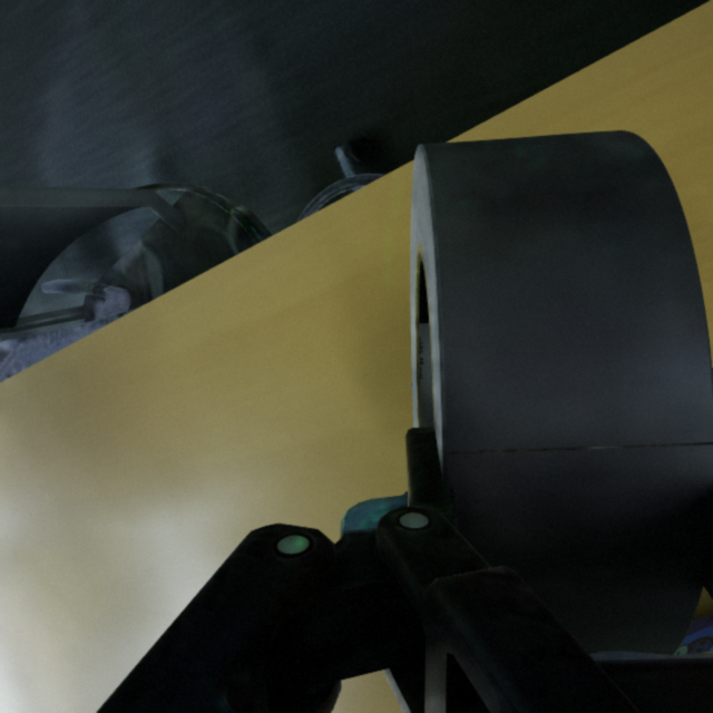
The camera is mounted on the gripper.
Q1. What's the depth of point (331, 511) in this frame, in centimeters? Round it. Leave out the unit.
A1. 65

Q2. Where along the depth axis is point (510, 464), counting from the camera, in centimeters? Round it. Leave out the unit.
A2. 14

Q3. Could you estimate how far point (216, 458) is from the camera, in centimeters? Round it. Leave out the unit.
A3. 72

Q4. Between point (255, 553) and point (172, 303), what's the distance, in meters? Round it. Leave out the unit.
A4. 0.60

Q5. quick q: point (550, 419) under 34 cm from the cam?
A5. yes

